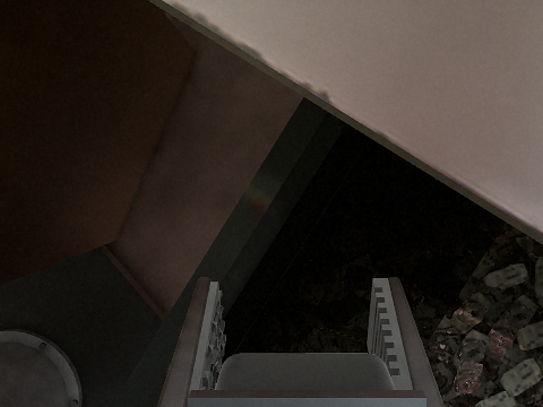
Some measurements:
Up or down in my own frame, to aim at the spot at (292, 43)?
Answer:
Up.
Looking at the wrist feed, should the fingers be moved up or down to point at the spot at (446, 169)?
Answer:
Up.
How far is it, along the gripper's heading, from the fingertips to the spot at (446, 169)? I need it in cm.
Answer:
Roughly 2.1 centimetres.
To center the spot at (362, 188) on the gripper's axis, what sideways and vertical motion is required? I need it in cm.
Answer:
Right: 6.2 centimetres and down: 14.9 centimetres.
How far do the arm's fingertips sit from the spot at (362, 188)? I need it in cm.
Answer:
Roughly 37.3 centimetres.
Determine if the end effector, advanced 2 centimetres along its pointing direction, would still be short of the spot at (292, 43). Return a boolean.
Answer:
True
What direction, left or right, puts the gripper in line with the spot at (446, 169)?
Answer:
Right.
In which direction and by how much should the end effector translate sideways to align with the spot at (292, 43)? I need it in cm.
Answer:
Left: 0.2 centimetres.
